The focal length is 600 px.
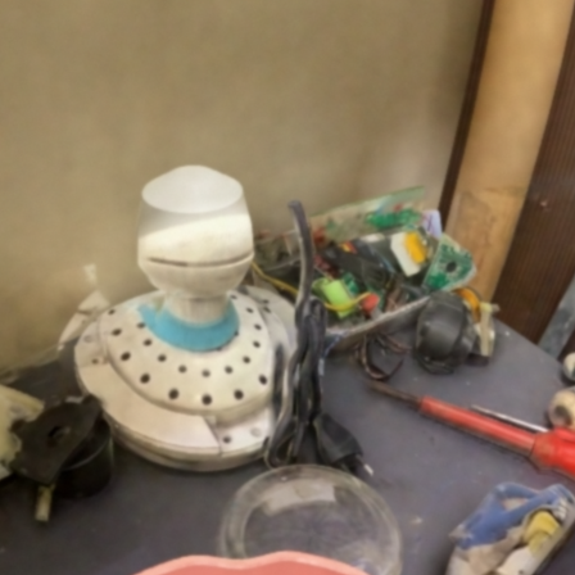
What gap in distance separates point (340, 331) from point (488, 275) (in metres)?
0.296

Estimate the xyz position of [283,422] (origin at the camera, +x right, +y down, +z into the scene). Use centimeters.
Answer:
(-0.2, 7.9, 34.3)

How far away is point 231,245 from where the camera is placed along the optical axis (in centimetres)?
32.2

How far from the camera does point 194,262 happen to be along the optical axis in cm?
31.6

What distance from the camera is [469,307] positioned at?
0.460 metres

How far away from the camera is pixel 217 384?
351mm

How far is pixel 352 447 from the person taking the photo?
1.160 ft

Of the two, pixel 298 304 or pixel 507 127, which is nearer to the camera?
pixel 298 304

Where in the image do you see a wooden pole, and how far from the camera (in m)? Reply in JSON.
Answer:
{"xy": [512, 120], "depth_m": 0.555}

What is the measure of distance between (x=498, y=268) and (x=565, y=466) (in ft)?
1.067

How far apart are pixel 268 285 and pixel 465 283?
6.66 inches

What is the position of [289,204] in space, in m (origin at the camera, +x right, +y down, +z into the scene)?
(0.001, -0.041, 0.295)

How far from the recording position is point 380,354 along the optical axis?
0.441 m

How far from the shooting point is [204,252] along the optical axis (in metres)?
0.315

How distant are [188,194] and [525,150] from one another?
0.401m

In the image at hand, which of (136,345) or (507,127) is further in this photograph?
(507,127)

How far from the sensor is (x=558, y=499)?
0.299 m
